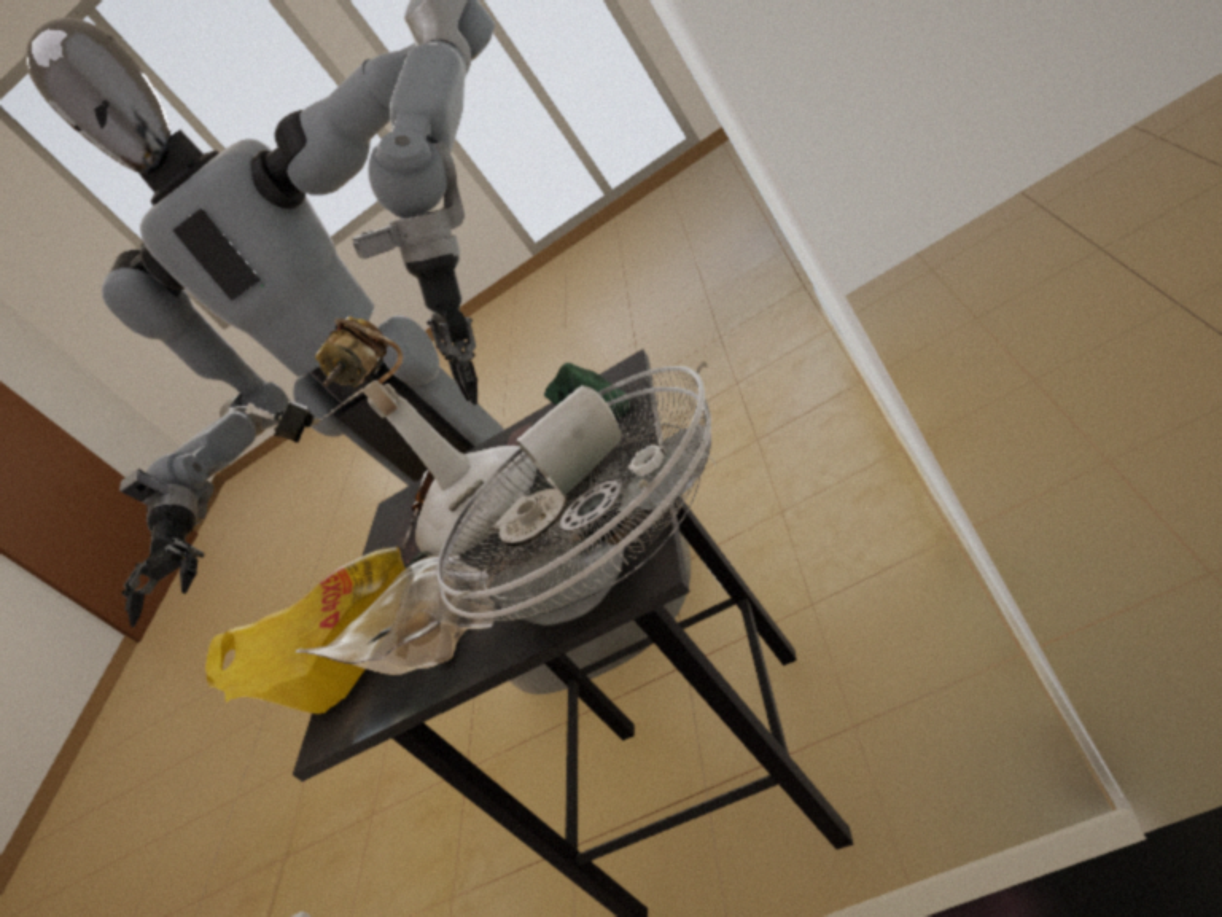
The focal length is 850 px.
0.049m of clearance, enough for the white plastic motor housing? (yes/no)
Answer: no
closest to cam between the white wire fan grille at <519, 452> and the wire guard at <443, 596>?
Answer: wire guard
